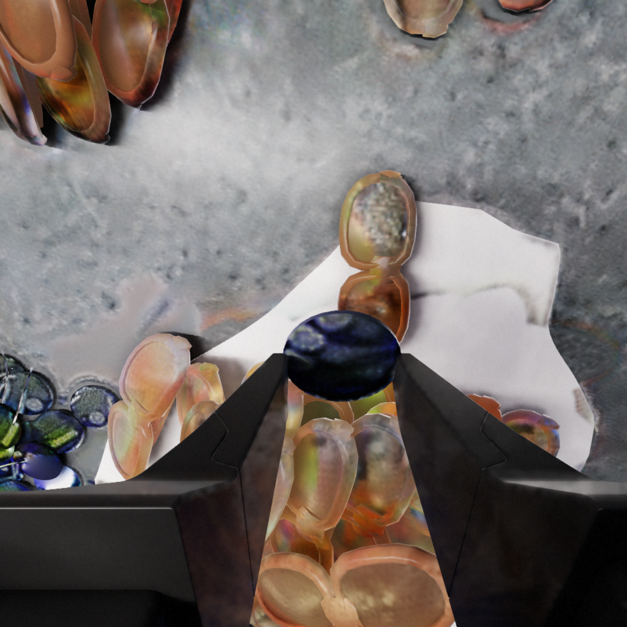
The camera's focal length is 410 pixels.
30 centimeters — is pixel column 168, row 260 closer than that to the camera? (yes/no) Yes.
What's the camera's distance to pixel column 191, row 29? In centimeters, please. Tell me briefly. Estimated at 20.7 centimeters.
How far does pixel column 621, row 373 sit from pixel column 168, row 260? In centimeters, please. Tell me briefly. Around 29.7 centimeters.
Camera-to-pixel column 181, row 214 range? In centimeters, please. Tell me briefly. Depth: 23.7 centimeters.
